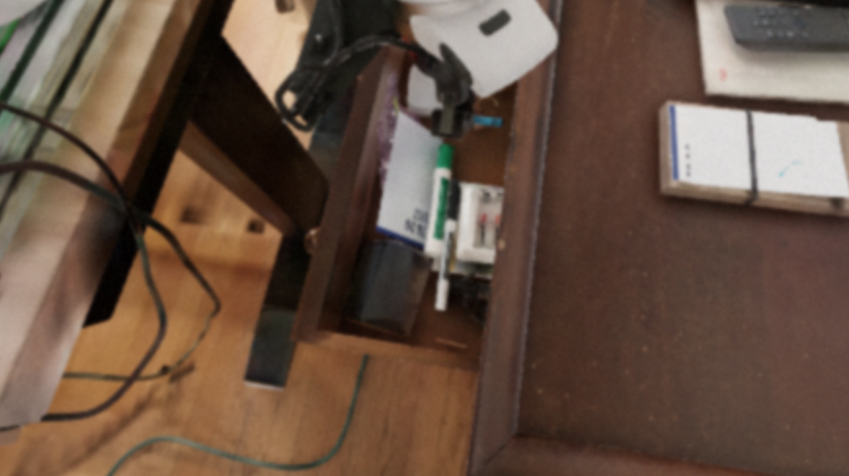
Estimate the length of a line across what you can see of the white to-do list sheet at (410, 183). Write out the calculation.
Actual size ≈ 12.4 cm
Opposite edges: (400, 239), (421, 125)
Size in the image = √((421 - 400)² + (239 - 125)²) = 116 px
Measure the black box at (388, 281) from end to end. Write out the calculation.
Actual size ≈ 8.1 cm
Opposite edges: (373, 327), (402, 242)
Size in the image = √((402 - 373)² + (327 - 242)²) = 90 px
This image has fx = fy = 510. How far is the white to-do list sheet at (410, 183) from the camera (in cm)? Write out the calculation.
Distance from the camera = focal length × actual size / size in the image = 510 × 12.4 / 116 = 54.5 cm
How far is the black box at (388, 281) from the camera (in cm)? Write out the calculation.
Distance from the camera = focal length × actual size / size in the image = 510 × 8.1 / 90 = 45.9 cm
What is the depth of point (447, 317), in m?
0.500
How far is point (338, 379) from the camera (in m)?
0.987
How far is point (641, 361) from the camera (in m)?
0.387
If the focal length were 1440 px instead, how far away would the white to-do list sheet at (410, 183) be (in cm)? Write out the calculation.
Distance from the camera = focal length × actual size / size in the image = 1440 × 12.4 / 116 = 153.9 cm
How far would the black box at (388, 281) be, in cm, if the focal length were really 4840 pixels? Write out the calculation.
Distance from the camera = focal length × actual size / size in the image = 4840 × 8.1 / 90 = 435.6 cm
